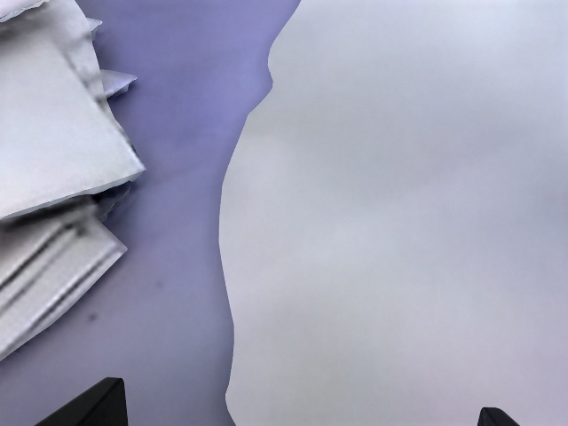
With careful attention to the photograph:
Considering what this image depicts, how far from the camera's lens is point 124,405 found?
10.6 centimetres

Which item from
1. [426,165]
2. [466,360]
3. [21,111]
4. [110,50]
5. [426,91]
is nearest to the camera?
[466,360]

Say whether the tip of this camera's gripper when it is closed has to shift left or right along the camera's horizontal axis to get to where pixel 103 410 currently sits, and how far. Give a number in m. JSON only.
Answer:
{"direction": "left", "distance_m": 0.030}

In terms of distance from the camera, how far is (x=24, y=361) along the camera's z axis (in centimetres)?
25.2

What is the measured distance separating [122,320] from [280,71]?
0.502ft

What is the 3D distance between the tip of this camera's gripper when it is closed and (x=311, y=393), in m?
0.13

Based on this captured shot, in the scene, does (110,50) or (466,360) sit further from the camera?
(110,50)

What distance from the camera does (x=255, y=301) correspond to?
0.26m

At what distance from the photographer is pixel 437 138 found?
0.979 ft

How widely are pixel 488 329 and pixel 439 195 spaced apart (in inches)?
2.56

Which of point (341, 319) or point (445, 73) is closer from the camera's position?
point (341, 319)

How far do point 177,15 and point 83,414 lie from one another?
315 mm

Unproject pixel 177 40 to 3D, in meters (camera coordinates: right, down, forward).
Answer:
(-0.060, -0.098, 0.354)

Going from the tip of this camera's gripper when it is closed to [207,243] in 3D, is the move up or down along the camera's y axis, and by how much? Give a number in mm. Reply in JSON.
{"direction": "up", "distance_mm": 22}

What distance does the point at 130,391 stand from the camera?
9.55 inches

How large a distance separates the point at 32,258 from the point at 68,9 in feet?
0.43

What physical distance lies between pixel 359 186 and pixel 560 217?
0.09 metres

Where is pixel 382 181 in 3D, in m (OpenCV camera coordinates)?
(0.045, -0.014, 0.286)

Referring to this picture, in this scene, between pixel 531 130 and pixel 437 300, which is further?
pixel 531 130

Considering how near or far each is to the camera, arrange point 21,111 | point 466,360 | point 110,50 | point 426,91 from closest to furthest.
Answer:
point 466,360, point 21,111, point 426,91, point 110,50

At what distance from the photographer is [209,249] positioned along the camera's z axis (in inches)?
10.86

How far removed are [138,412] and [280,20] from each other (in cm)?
22.7

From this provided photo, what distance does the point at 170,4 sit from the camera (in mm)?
372

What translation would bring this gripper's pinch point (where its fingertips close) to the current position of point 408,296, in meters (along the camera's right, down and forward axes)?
(0.048, -0.001, 0.148)

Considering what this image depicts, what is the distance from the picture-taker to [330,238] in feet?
0.89

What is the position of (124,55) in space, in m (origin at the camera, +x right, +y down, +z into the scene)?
(-0.089, -0.088, 0.350)

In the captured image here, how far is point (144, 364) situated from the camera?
24.8 centimetres
